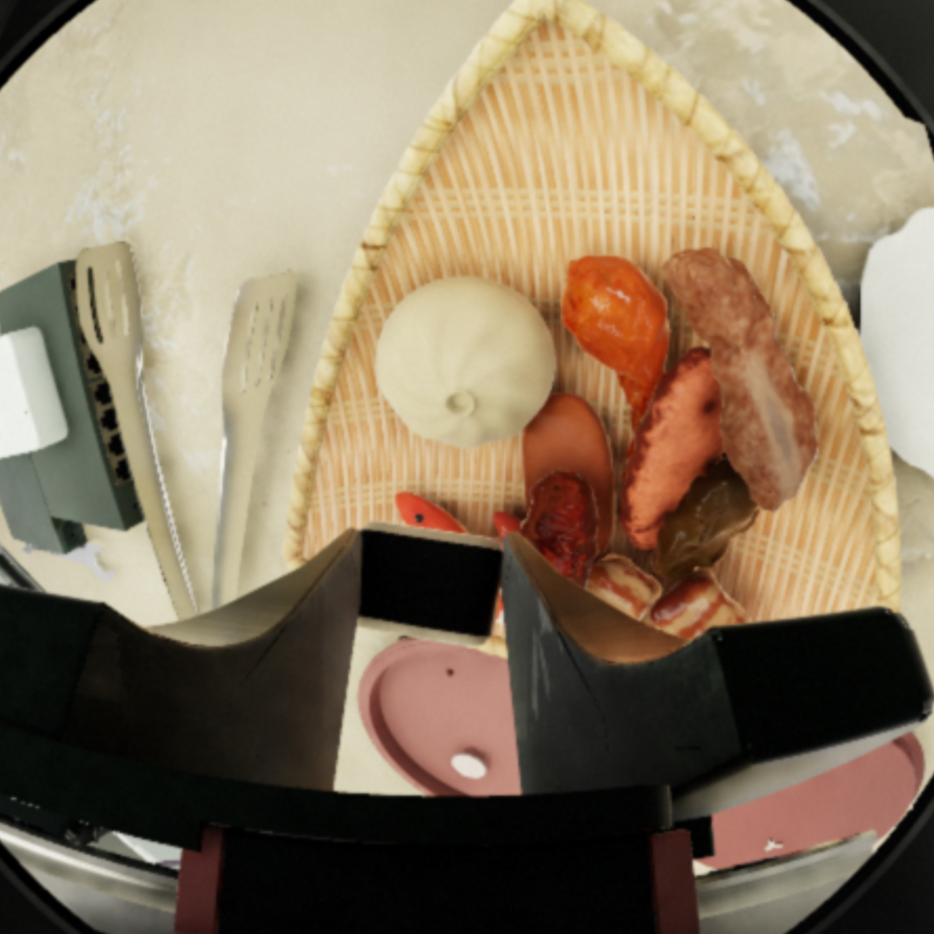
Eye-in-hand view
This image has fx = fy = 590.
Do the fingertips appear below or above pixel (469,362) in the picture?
Below
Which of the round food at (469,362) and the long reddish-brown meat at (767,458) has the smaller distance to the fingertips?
The round food
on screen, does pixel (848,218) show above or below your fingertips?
Above
